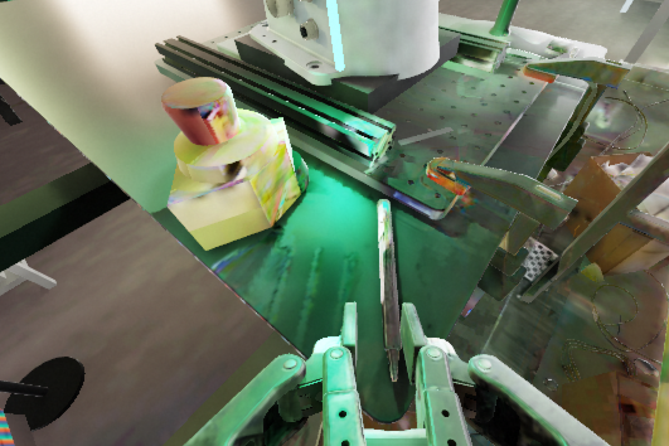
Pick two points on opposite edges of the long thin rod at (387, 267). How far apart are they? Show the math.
Real span ~ 12.7 cm
Edge pixels: (383, 199), (394, 381)
Span in the image = sqrt((394 - 383)**2 + (381 - 199)**2) = 182 px
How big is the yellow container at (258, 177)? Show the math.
Real span ~ 11.0 cm
Edge pixels: (197, 78), (253, 232)
Span in the image = sqrt((253 - 197)**2 + (232 - 78)**2) = 164 px
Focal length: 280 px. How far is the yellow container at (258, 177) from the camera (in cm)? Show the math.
Distance = focal length * real span / span in the image = 280 * 11.0 / 164 = 18.8 cm
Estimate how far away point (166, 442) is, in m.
0.86
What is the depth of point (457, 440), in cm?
7.8
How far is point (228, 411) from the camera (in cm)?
9.0
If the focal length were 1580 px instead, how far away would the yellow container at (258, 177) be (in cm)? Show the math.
Distance = focal length * real span / span in the image = 1580 * 11.0 / 164 = 106.0 cm
